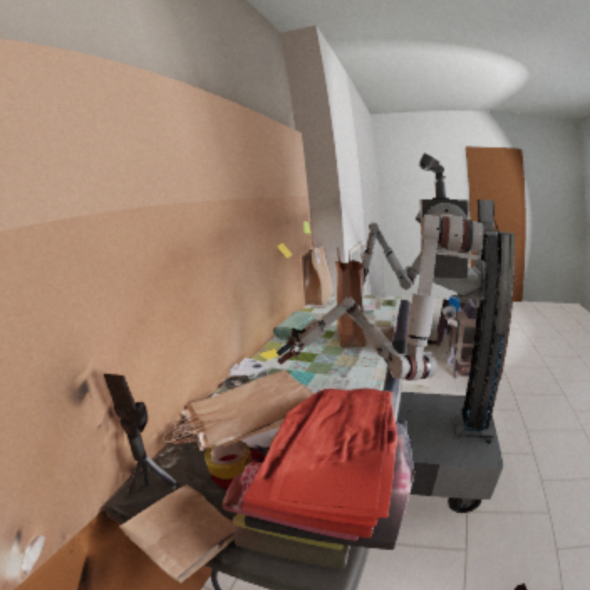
Let me check the distance from the pink patterned fabric at (x=233, y=496) to the small kraft paper packet at (x=198, y=528).

14.2 cm.

Let me check the distance from the point at (x=305, y=403) to the point at (x=319, y=292).

124.9 cm.

Let me check the distance from the olive green folded fabric at (x=297, y=547) to the flat kraft paper bags at (x=223, y=426).

41.3 cm.

